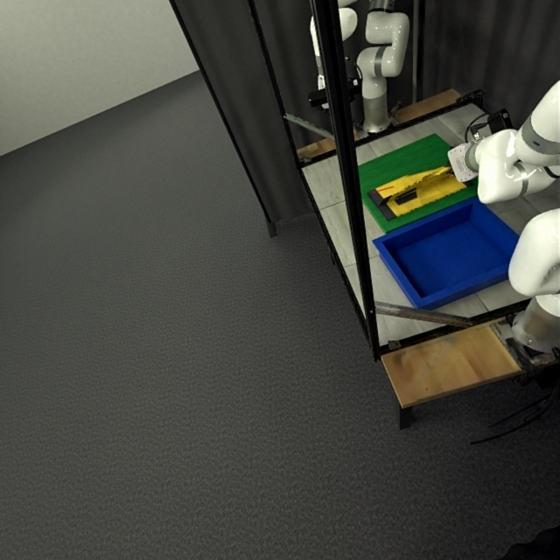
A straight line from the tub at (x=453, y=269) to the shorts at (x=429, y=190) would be 29 centimeters long.
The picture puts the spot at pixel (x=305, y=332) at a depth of 192 centimeters.
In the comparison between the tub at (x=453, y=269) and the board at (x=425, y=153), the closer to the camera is the tub.
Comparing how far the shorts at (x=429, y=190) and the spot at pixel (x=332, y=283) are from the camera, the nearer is the shorts at (x=429, y=190).
